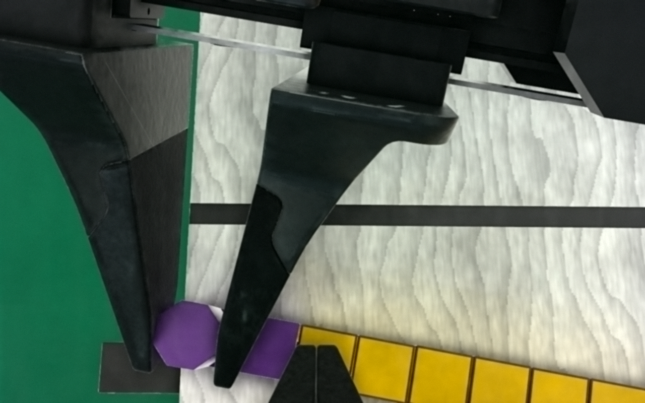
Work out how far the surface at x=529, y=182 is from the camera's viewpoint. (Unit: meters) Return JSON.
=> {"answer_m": 0.173}
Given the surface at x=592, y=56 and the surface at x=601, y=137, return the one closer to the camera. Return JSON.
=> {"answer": "surface at x=592, y=56"}
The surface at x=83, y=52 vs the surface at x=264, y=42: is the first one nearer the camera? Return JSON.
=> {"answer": true}
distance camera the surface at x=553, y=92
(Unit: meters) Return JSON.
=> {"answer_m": 0.178}
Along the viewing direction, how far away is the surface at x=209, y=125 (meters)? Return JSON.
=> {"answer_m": 0.175}
